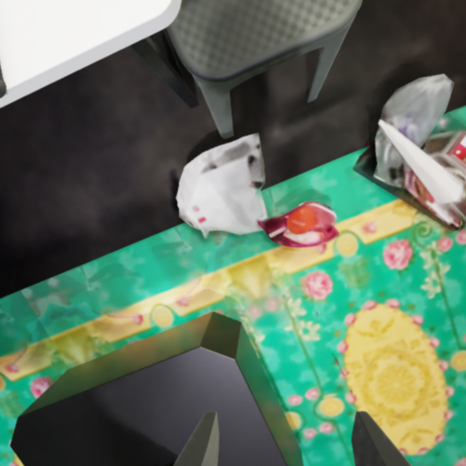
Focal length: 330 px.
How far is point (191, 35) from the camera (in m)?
0.444
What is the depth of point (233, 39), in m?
0.445
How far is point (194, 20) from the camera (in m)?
0.440
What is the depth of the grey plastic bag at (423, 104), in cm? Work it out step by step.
Real size ≈ 11.4 cm
Endpoints: (400, 87), (440, 117)
Size in pixels = sqrt((440 - 400)^2 + (117 - 87)^2) = 50 px
Distance from the camera = focal length * real size / size in pixels = 330 * 11.4 / 50 = 75.2 cm
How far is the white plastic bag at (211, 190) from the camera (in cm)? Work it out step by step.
Real size ≈ 22.1 cm
Endpoints: (176, 196), (265, 181)
Size in pixels = sqrt((265 - 176)^2 + (196 - 181)^2) = 90 px
Distance from the camera = focal length * real size / size in pixels = 330 * 22.1 / 90 = 81.0 cm
